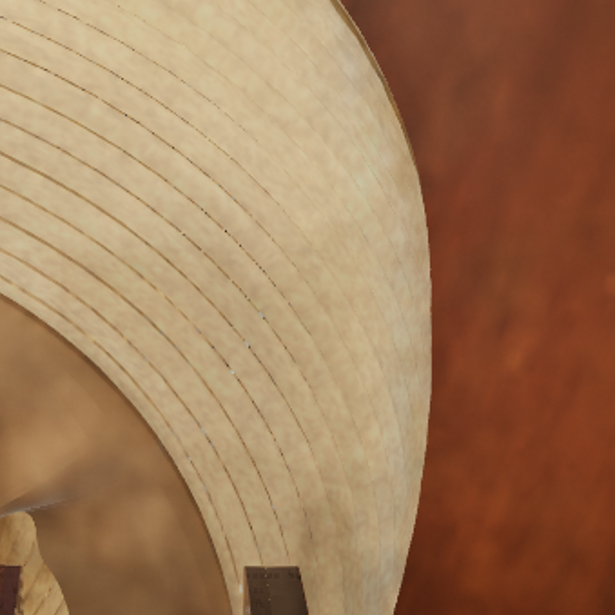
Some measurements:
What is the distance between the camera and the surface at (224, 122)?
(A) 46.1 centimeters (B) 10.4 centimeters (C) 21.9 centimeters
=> C
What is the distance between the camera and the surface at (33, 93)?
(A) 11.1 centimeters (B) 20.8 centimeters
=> B
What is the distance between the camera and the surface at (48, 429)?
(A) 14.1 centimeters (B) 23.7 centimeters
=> B
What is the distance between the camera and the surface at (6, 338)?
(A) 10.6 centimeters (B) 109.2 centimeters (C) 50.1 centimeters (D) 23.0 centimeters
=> D
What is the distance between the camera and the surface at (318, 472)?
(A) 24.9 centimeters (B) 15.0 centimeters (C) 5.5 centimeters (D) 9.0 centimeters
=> A
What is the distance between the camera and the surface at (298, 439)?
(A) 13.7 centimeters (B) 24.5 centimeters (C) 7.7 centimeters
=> B
